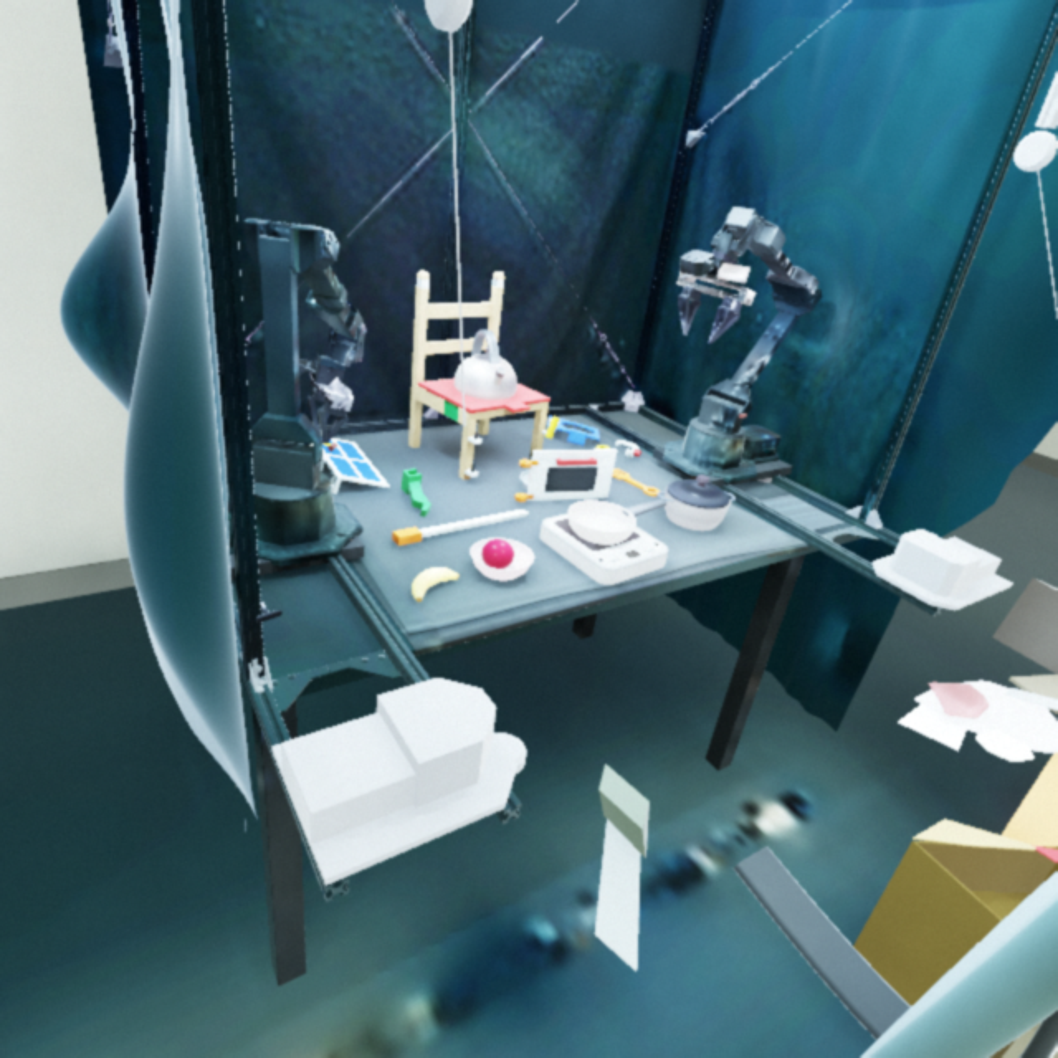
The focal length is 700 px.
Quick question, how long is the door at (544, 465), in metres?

0.19 meters.

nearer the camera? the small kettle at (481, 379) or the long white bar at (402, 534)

The long white bar.

